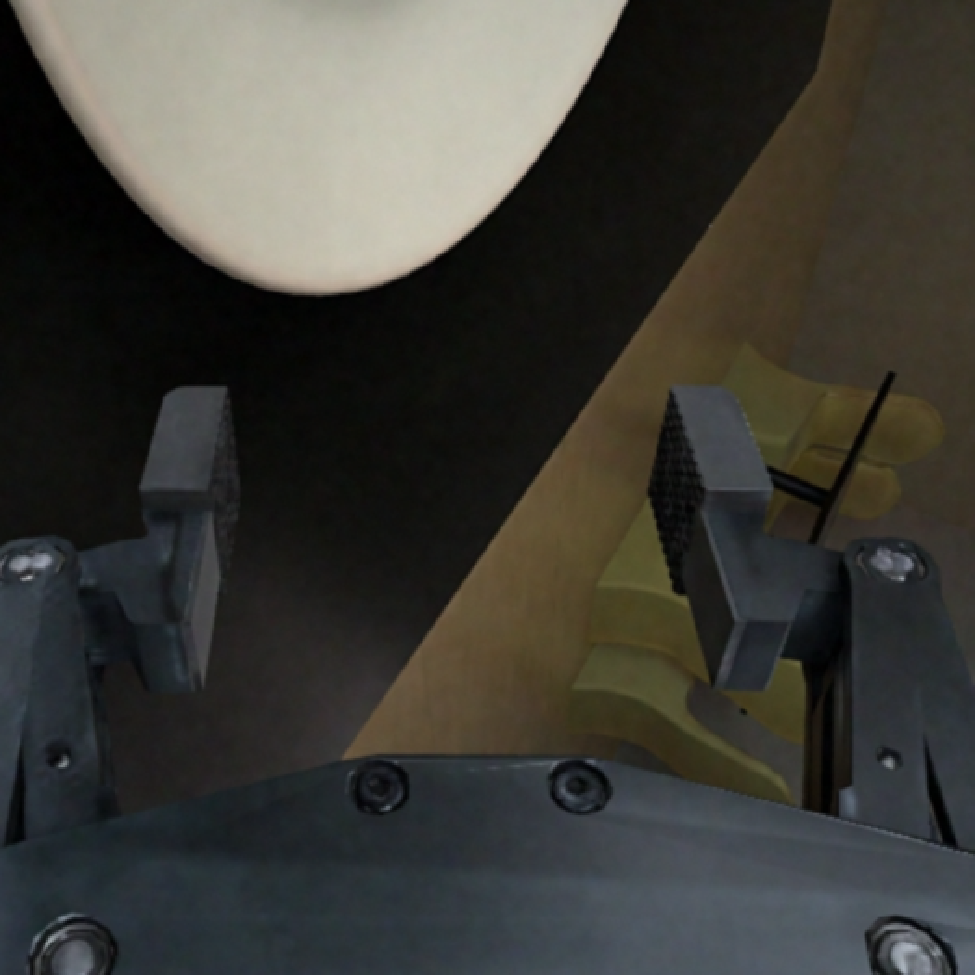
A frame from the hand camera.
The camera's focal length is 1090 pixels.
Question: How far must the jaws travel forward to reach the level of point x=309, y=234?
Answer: 3.7 centimeters

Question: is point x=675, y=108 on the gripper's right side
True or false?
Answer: true

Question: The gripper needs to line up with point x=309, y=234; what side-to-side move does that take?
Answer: left 1.9 centimeters

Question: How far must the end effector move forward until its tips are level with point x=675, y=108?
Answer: 22.5 centimeters

